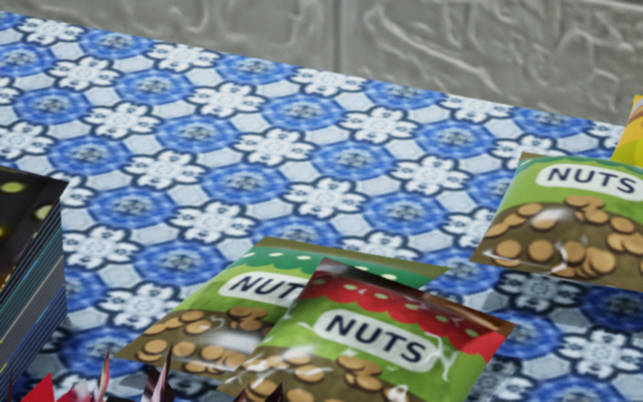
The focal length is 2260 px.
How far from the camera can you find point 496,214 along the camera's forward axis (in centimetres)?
99.7

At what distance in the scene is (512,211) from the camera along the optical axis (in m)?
0.990

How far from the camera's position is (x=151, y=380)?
2.897 feet

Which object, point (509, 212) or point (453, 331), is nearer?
point (453, 331)

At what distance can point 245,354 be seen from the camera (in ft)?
3.041

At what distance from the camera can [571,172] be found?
1000mm

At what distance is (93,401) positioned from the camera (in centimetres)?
87.7

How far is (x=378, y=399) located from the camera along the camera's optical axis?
0.898 meters

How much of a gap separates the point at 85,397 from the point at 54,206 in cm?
9.6

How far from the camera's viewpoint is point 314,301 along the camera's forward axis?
93.0 centimetres

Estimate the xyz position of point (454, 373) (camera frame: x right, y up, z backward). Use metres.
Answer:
(0.054, -0.070, -0.914)

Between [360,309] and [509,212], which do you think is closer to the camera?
[360,309]

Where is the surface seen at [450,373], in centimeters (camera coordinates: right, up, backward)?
(5.2, -7.0, -91.3)

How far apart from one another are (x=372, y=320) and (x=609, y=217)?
125 millimetres

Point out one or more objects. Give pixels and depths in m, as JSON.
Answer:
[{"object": "nut bag", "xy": [574, 201], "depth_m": 0.983}]

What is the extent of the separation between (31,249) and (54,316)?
0.048m

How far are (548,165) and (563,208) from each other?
3.5 cm

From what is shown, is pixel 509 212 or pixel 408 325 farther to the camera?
pixel 509 212
